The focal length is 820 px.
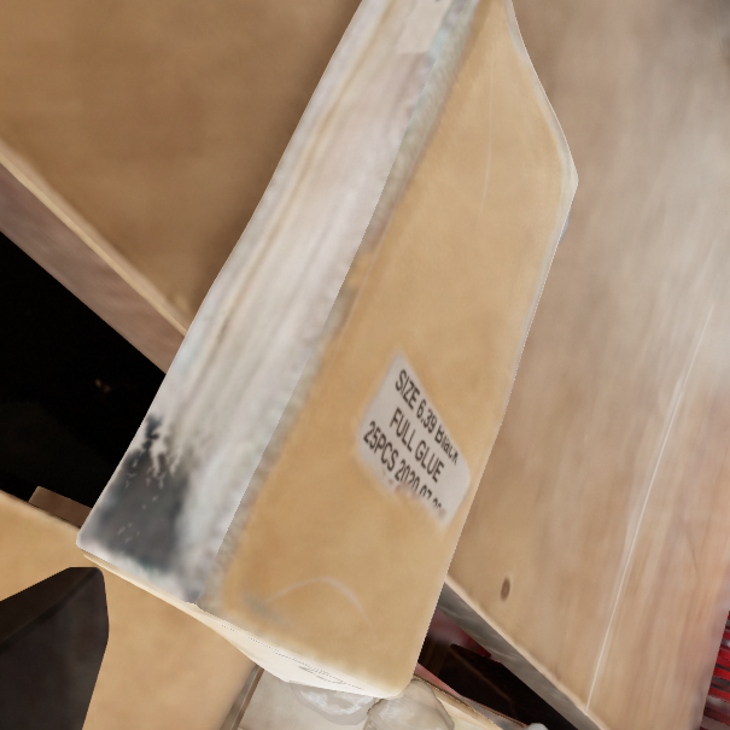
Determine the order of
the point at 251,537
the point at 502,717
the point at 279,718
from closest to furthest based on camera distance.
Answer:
the point at 251,537 → the point at 279,718 → the point at 502,717

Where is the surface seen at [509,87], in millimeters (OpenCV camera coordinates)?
(40, -78, 230)

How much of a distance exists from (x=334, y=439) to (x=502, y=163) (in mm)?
100

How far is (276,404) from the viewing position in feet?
0.531

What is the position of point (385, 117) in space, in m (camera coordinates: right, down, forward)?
(0.005, -0.057, 0.191)

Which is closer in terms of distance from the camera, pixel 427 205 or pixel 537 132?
pixel 427 205

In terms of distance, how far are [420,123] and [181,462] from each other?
93 mm

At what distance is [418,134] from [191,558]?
105 millimetres

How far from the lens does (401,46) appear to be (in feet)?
0.676

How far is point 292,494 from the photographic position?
165 mm

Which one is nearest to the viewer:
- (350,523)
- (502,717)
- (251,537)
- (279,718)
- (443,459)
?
(251,537)

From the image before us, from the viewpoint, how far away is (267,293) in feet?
0.597

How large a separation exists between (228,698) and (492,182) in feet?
0.629

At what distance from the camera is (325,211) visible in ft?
0.613

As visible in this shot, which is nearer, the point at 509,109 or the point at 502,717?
the point at 509,109

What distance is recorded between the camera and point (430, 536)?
0.212 m

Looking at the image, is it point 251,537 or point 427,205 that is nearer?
point 251,537

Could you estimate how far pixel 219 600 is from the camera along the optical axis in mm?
150

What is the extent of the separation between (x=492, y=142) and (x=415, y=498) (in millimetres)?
97

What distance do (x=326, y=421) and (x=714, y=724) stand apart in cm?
68.6

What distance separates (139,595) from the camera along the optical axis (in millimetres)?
285

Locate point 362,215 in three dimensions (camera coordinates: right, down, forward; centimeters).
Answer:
(-0.1, -3.3, 18.0)

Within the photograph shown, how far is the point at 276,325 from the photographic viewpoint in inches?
6.88
